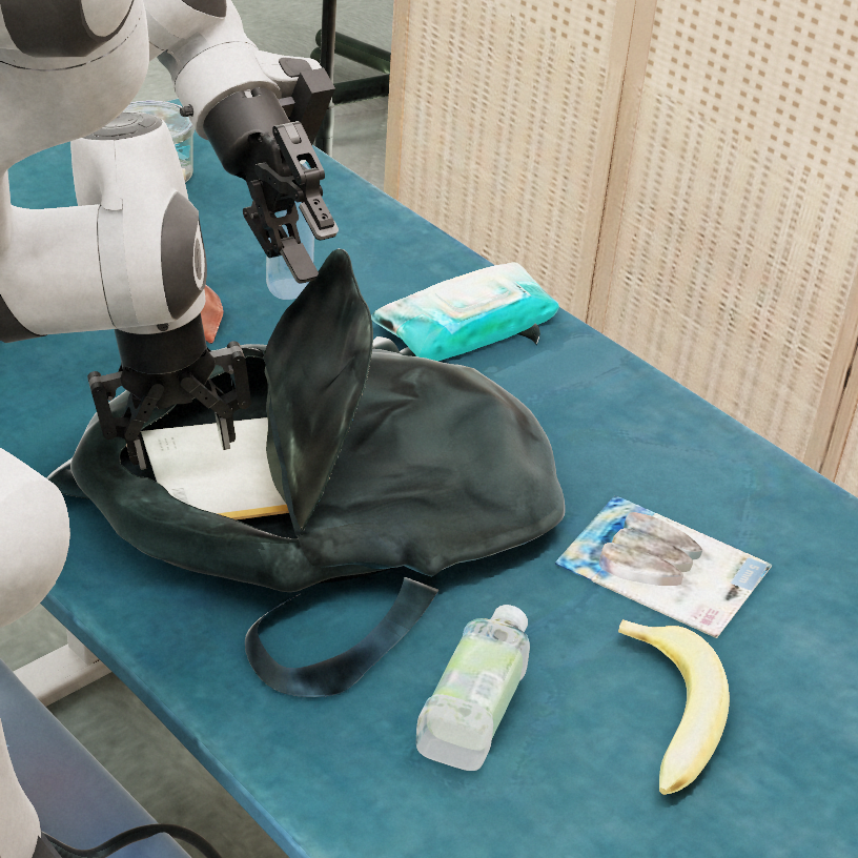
The distance between the lens and the yellow banana is 1.33 m.
The clear bottle at (498, 670) has a width of 0.06 m.
